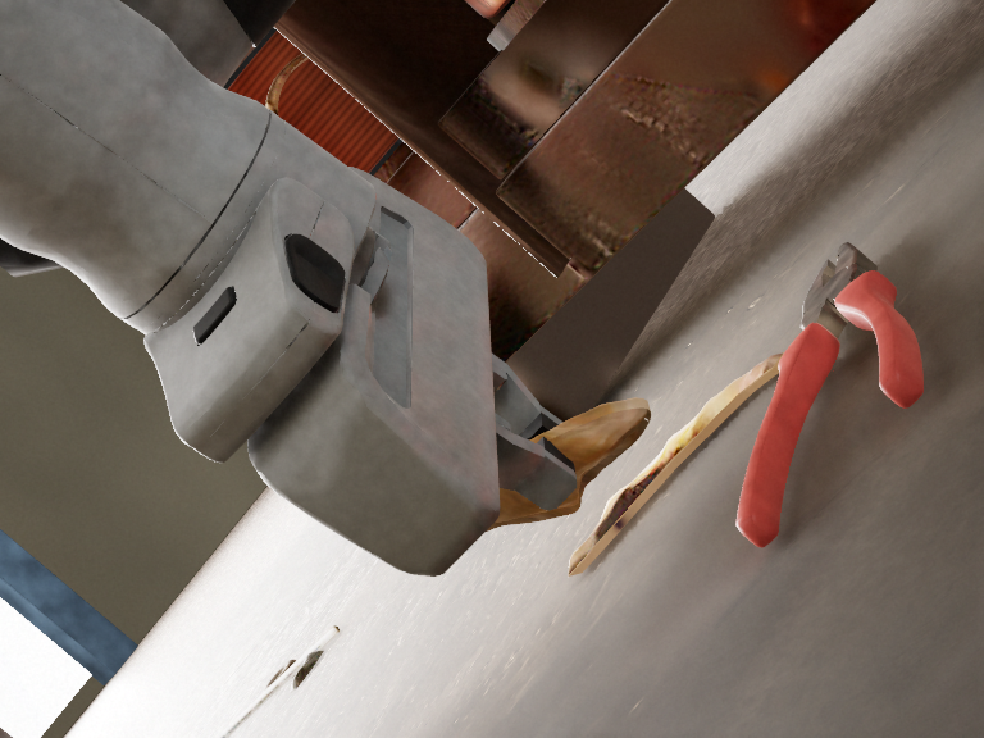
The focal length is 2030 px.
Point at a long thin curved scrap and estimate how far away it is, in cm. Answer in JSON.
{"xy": [656, 473], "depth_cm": 81.5}
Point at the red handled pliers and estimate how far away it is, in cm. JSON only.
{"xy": [798, 369], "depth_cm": 70.4}
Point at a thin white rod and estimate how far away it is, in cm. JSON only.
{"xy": [237, 720], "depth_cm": 142.4}
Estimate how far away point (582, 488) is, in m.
0.758
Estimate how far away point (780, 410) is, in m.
0.683
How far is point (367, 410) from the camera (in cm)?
63.0
